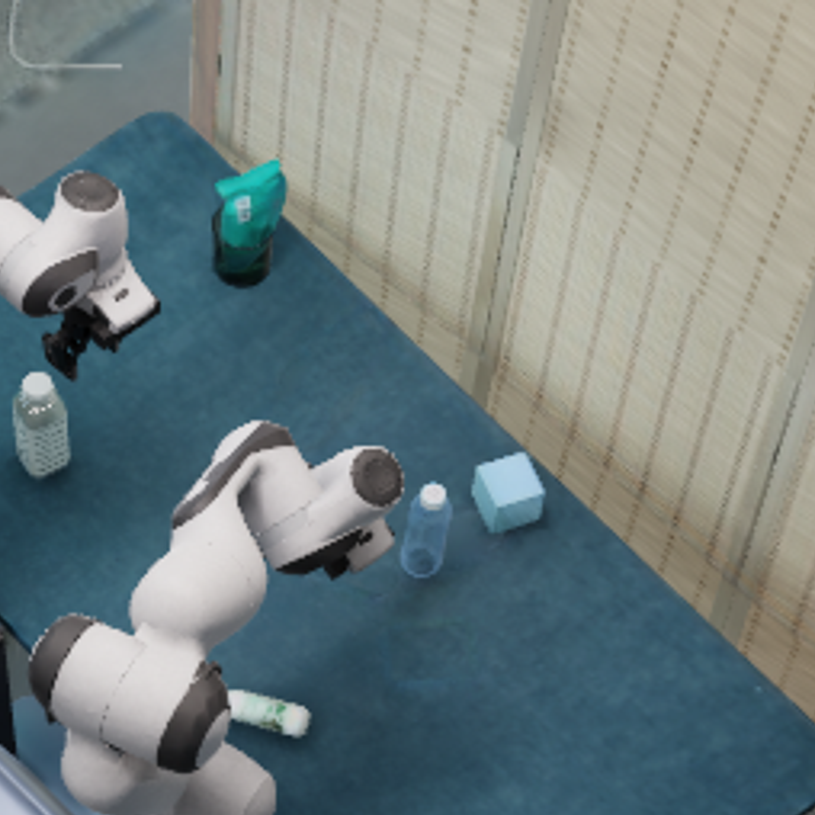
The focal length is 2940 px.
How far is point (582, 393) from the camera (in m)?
4.223
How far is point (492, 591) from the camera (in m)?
3.916
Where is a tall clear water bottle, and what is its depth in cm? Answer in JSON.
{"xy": [428, 559], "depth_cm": 387.8}
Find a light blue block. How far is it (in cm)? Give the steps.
Pixel: (511, 492)
Endpoints: (492, 462), (522, 522)
Apparent size = sqrt((522 - 492)^2 + (522 - 462)^2) = 67 px
Real size: about 9.2 cm
Depth = focal length * real size / apparent size = 2940 * 9.2 / 67 = 403.7 cm
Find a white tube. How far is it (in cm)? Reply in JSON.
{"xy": [287, 720], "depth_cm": 375.2}
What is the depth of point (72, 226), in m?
3.424
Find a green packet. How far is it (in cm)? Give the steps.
Pixel: (255, 216)
Endpoints: (249, 170), (259, 243)
Apparent size = sqrt((259 - 249)^2 + (243 - 170)^2) = 74 px
Real size: about 10.6 cm
Depth = focal length * real size / apparent size = 2940 * 10.6 / 74 = 421.1 cm
